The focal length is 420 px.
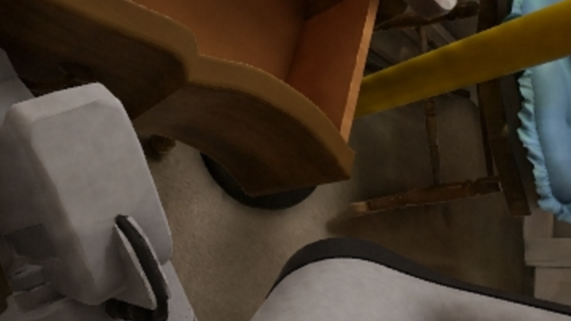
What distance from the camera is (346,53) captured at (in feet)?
1.063

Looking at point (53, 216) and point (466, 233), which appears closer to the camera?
point (53, 216)

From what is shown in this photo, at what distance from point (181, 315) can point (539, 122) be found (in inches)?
28.91

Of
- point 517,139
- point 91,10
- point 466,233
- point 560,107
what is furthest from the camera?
point 466,233

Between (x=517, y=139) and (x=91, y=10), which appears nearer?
(x=91, y=10)

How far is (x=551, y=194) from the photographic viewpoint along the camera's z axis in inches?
28.88

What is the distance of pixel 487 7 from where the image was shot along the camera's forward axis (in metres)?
0.852

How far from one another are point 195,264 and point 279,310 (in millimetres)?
593

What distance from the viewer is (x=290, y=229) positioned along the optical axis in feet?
3.039

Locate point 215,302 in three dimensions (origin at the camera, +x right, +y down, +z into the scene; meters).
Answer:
(-0.133, 0.264, 0.777)

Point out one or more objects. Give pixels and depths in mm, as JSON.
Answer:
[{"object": "blue chair seat cushion", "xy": [552, 136], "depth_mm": 748}]

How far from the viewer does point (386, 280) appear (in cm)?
23.5

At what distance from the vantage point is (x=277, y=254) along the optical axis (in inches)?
35.08

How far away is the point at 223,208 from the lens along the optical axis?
824 mm

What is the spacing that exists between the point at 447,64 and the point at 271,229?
1.583 ft

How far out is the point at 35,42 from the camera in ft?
0.648

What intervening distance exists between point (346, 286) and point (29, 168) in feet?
0.518

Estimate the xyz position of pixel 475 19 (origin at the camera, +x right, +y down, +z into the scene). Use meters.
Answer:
(0.540, -0.404, 1.262)
